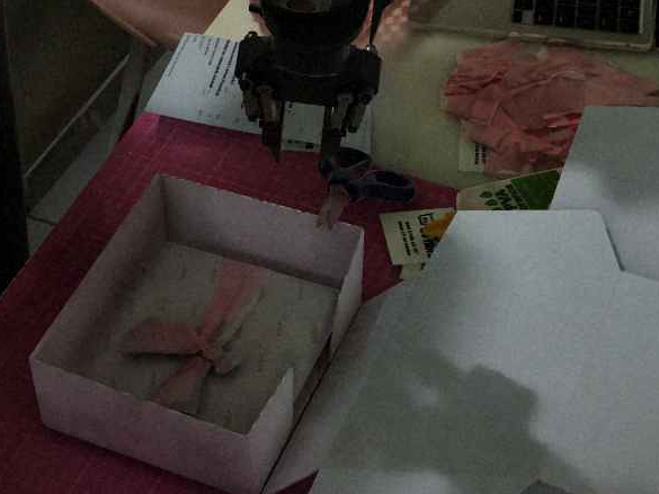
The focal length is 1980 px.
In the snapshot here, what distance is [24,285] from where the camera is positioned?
150.9cm

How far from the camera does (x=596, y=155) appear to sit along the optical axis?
1488mm

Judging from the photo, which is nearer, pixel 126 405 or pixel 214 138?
pixel 126 405

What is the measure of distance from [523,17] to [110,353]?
549mm

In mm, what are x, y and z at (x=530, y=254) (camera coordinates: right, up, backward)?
(144, -6, -1427)

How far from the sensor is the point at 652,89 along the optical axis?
1701 millimetres

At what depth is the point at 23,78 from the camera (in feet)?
8.357

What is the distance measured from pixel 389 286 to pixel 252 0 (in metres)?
0.353

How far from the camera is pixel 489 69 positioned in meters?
1.683

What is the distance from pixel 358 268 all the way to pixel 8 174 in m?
0.346

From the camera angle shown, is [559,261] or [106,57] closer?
[559,261]

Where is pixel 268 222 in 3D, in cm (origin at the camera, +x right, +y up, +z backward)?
(-4.6, 1.9, -148.4)

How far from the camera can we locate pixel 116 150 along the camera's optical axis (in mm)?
1626

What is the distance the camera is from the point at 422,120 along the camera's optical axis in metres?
1.666

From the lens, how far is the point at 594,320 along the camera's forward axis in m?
1.347

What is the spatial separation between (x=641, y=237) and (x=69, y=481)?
1.447ft

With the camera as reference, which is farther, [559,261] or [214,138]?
[214,138]

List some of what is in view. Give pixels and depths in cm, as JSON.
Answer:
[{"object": "white folded sheet", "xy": [490, 353], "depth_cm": 135.3}, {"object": "blue scissors", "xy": [401, 186], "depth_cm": 158.9}]
